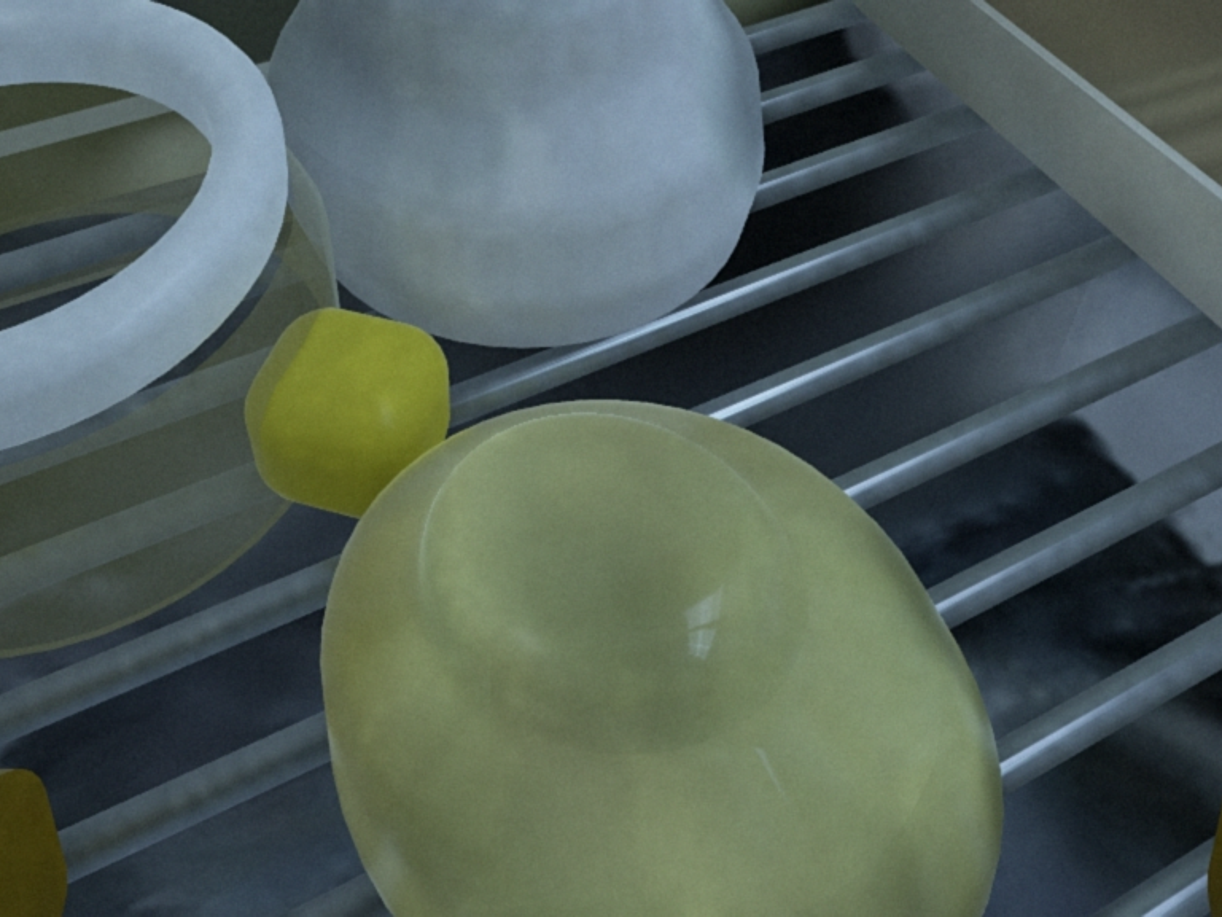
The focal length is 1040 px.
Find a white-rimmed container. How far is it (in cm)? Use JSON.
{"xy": [51, 559], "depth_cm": 11.2}
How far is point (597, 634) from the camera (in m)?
0.072
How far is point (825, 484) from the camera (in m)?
0.095
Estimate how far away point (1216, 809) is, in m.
0.306
